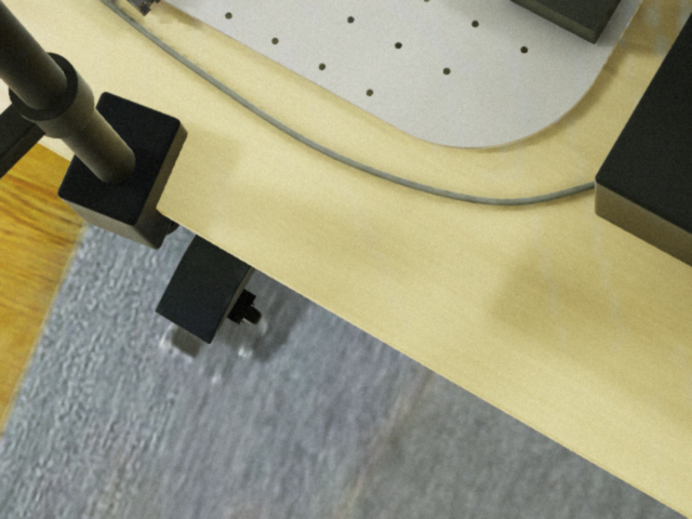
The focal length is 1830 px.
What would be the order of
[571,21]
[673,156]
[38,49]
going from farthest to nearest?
[571,21], [673,156], [38,49]

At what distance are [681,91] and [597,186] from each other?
0.078 metres

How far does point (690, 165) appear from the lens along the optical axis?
111.8cm

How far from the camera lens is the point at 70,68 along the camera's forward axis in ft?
3.499

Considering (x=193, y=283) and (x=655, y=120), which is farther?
(x=193, y=283)

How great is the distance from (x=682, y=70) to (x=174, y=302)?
3.472 feet

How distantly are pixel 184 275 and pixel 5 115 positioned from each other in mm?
1021

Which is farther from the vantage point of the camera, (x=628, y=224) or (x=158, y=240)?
(x=158, y=240)

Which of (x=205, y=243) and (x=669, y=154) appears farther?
(x=205, y=243)

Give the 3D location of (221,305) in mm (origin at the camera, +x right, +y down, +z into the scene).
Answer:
(-142, 52, 2079)

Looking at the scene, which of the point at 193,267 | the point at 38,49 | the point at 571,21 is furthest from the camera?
the point at 193,267

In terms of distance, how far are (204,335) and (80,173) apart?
86.4cm

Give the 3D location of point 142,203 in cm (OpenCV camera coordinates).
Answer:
(-13.7, -3.7, 122.7)

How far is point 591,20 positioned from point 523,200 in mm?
127

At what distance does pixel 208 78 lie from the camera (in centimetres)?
126.4

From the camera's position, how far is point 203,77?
1265 millimetres

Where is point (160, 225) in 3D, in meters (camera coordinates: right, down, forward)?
(-0.130, -0.024, 1.280)

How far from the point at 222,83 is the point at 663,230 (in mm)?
324

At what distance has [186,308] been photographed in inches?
82.33

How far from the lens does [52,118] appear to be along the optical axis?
1.062 m

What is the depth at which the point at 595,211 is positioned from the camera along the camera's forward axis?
1.205 metres

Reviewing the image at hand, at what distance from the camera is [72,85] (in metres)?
1.064

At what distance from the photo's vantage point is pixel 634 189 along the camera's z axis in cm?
111.9
